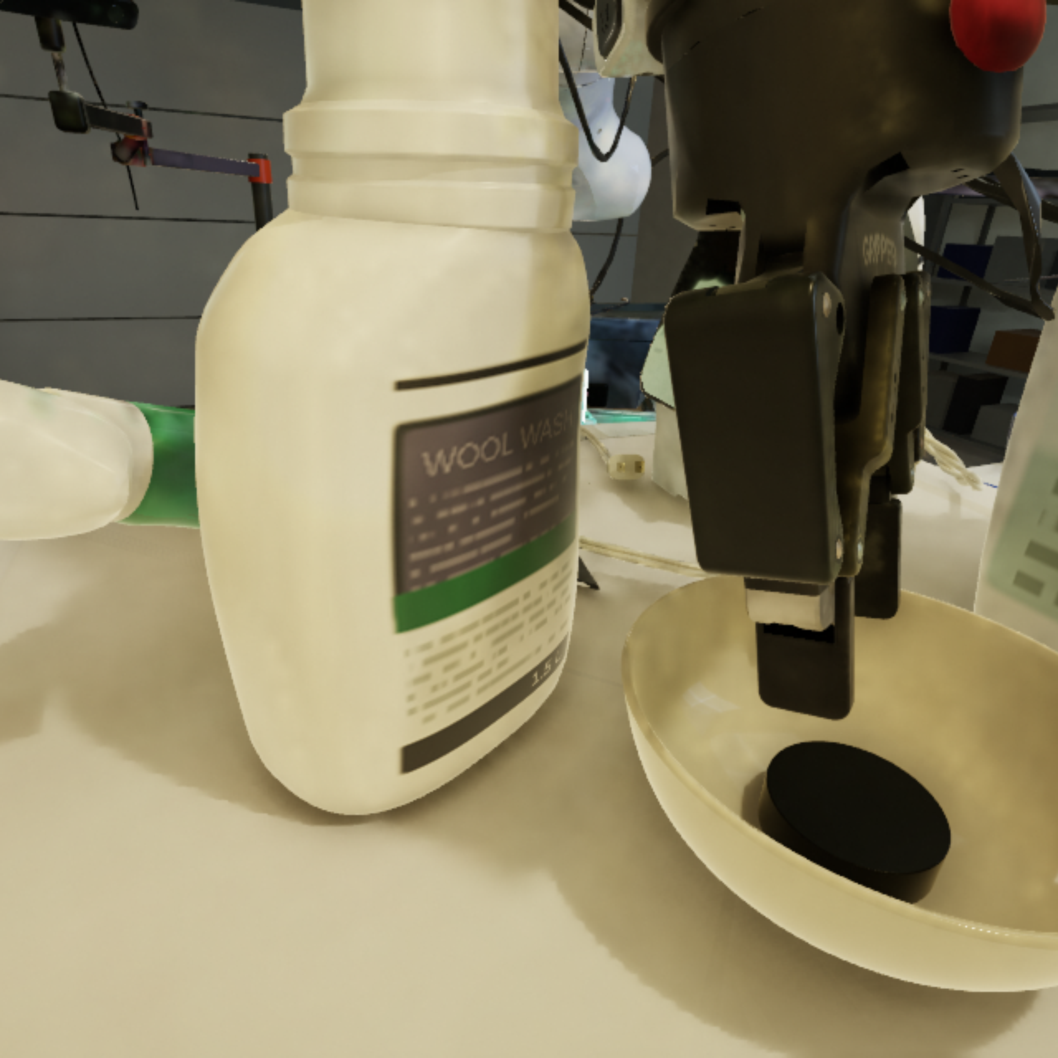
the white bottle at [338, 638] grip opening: 11cm
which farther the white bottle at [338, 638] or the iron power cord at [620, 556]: the iron power cord
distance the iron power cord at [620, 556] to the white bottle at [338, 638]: 19cm
